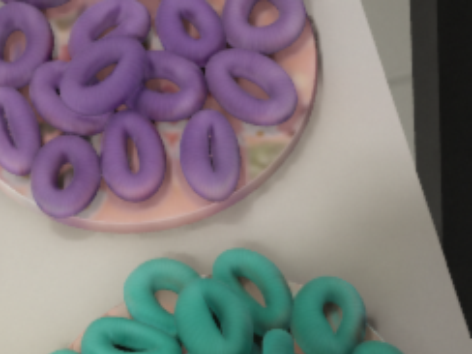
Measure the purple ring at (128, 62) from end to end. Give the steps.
Actual size ≈ 2.7 cm
Opposite edges: (69, 109), (138, 40)
Size in pixels = √((138 − 69)² + (109 − 40)²) = 98 px
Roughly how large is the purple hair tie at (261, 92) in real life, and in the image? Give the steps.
Actual size ≈ 2.8 cm
Opposite edges: (207, 65), (295, 109)
Size in pixels = √((295 − 207)² + (109 − 65)²) = 98 px
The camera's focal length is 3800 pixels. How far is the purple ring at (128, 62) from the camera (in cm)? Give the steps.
Depth = focal length × actual size / size in pixels = 3800 × 2.7 / 98 = 104.7 cm
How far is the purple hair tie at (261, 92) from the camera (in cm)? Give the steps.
Depth = focal length × actual size / size in pixels = 3800 × 2.8 / 98 = 108.6 cm
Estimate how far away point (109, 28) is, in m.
1.053
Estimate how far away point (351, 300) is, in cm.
99.0
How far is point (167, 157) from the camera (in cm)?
102.9
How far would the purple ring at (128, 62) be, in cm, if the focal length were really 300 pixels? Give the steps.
Depth = focal length × actual size / size in pixels = 300 × 2.7 / 98 = 8.3 cm
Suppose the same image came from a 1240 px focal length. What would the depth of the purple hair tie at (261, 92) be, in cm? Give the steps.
Depth = focal length × actual size / size in pixels = 1240 × 2.8 / 98 = 35.4 cm
